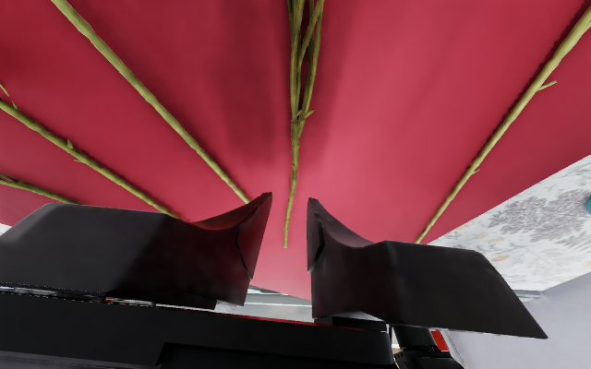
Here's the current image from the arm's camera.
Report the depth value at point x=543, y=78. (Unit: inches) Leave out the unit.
4.6
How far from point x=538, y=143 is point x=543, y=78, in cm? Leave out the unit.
7.1
